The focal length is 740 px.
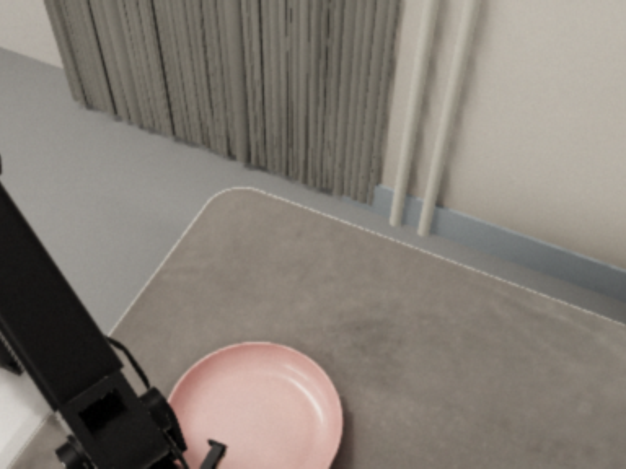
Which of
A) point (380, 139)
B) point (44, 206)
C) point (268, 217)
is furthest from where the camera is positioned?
point (44, 206)

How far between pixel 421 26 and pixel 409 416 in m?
0.932

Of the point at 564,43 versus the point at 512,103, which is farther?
the point at 512,103

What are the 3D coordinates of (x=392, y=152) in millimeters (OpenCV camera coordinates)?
(199, -207, 1856)

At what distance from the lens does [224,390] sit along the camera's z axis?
2.836ft

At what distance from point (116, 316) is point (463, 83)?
0.986 metres

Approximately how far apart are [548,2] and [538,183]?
18.39 inches

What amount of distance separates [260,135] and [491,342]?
1.220 meters

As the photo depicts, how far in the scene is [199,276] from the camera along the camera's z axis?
970mm

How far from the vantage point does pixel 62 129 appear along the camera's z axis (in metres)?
2.222

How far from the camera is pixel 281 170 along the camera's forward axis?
207.9 cm

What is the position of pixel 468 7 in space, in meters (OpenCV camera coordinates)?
(0.304, -0.444, 1.437)

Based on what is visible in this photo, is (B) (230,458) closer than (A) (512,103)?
Yes

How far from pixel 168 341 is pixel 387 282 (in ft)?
0.941

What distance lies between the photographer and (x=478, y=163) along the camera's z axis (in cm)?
175.8

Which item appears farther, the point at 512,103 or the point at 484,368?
the point at 512,103

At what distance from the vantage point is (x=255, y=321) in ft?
3.044

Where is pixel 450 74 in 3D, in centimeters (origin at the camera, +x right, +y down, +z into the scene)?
(29.5, -34.4, 157.6)

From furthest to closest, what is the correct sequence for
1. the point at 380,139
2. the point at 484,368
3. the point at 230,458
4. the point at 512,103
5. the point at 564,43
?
the point at 380,139
the point at 512,103
the point at 564,43
the point at 484,368
the point at 230,458

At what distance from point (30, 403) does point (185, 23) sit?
1.207 m

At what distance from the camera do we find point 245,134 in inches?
79.63

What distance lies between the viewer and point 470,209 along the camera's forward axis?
6.172 ft

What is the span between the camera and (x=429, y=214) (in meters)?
1.918
